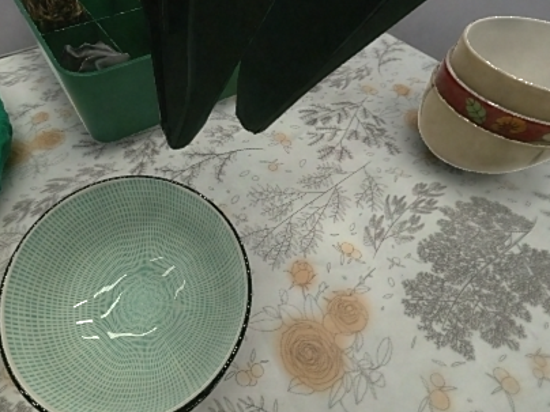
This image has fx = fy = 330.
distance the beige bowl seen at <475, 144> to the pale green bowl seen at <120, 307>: 297 millimeters
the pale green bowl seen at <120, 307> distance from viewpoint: 173 millimeters
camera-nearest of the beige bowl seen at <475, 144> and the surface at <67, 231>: the surface at <67, 231>
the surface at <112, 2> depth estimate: 395 millimeters
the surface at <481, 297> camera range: 294 millimeters
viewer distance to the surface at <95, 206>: 164 millimeters
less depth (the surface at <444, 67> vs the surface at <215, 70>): the surface at <215, 70>
